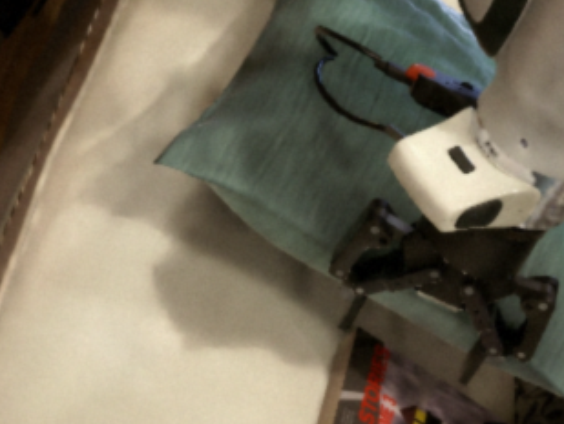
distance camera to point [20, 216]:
4 ft.
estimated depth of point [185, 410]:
4 ft.
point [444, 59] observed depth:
4 ft.
